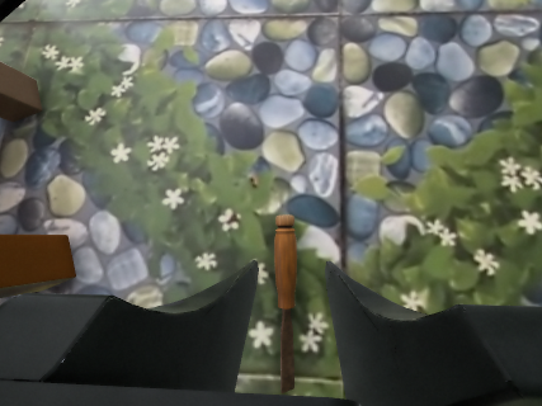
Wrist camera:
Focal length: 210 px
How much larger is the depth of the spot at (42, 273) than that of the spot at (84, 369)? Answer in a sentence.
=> Seen from the camera, the spot at (42, 273) lies further off than the spot at (84, 369) by about 171 millimetres.
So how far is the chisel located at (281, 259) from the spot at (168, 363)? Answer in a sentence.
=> The distance from the chisel located at (281, 259) to the spot at (168, 363) is 136 millimetres.
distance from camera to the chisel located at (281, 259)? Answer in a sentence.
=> The chisel located at (281, 259) lies at roughly 183 millimetres from the camera.
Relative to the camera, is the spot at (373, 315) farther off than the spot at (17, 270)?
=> no
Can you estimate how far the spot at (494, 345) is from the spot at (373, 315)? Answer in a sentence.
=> In the real scene, the spot at (373, 315) and the spot at (494, 345) are separated by 38 millimetres, point to point.
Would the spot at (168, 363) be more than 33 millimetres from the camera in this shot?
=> yes
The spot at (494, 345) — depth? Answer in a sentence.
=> The camera is separated from the spot at (494, 345) by 24 millimetres.
